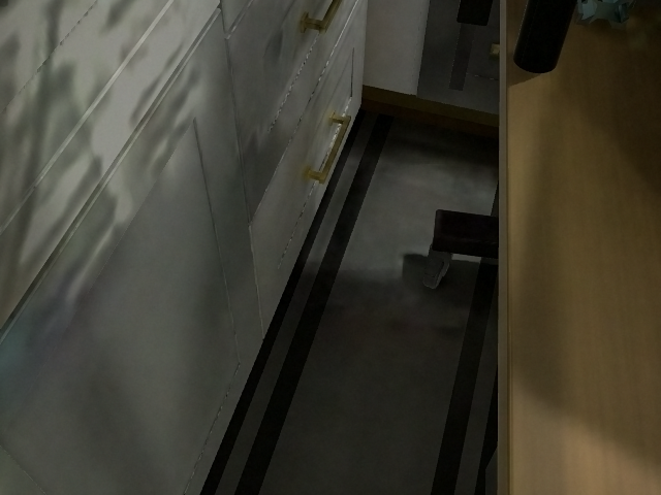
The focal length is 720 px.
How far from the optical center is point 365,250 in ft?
4.369

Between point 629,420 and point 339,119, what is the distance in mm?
855

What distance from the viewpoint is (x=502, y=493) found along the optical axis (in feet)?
1.115

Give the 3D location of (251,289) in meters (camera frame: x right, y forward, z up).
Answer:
(-0.103, 0.939, -0.054)

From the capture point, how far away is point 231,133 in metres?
0.719

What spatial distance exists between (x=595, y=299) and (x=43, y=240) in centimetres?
32.4

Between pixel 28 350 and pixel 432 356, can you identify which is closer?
pixel 28 350

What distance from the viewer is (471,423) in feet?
3.715

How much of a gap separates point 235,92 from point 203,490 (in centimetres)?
63.3

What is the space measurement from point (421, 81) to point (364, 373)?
567 millimetres

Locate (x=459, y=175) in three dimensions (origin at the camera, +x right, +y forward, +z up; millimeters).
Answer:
(257, 1445, 144)

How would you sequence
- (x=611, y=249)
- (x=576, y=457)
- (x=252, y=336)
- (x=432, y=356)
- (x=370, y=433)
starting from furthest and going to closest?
(x=432, y=356)
(x=370, y=433)
(x=252, y=336)
(x=611, y=249)
(x=576, y=457)

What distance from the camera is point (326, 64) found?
1.040 m

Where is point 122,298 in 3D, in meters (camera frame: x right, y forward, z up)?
(-0.165, 0.574, -0.041)

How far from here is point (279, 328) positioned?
1230mm

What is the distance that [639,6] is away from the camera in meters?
0.573

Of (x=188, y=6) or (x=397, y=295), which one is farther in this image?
(x=397, y=295)

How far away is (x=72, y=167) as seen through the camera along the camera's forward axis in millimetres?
451

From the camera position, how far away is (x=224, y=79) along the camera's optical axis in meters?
0.664

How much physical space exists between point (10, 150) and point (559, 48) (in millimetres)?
363

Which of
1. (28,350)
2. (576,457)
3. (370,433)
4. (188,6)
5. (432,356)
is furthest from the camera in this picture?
(432,356)

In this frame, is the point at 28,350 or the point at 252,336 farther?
the point at 252,336

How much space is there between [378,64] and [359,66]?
11.9 centimetres
